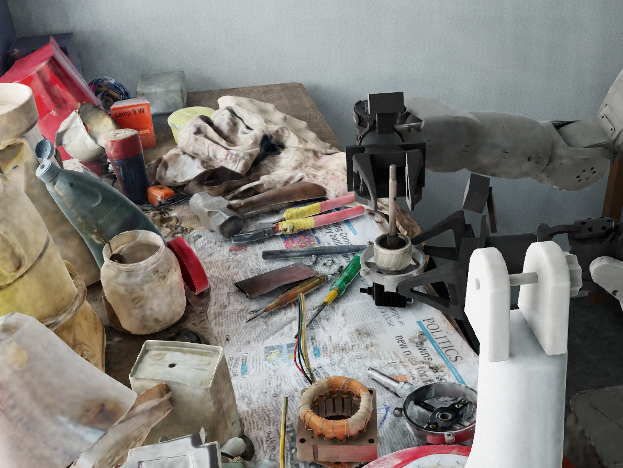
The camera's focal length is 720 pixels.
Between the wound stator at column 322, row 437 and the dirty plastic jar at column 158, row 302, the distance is 287 millimeters.
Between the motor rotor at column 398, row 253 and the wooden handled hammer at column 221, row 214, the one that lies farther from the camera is the wooden handled hammer.
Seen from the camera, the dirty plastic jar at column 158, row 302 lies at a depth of 849 millimeters.
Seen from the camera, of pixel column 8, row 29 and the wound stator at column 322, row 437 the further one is pixel column 8, row 29.
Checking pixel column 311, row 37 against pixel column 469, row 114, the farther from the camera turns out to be pixel column 311, row 37.
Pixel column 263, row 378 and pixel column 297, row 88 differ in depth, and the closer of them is pixel column 263, row 378.
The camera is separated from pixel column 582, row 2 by 1639 millimeters.
